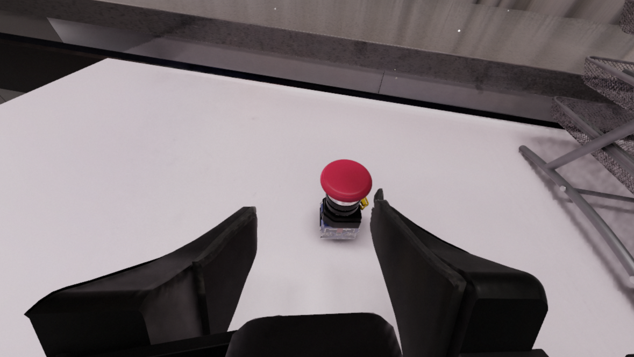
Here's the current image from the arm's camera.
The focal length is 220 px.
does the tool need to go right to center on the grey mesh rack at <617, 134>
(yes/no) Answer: Yes.
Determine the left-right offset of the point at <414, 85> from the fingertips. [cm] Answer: right: 17.1
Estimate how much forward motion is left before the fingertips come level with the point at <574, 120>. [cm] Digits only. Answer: 14.1
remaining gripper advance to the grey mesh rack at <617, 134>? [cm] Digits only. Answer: 8.6
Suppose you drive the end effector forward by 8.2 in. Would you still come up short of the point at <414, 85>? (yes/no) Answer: Yes.
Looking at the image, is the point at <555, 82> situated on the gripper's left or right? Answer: right
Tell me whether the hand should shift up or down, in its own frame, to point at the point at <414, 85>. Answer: up
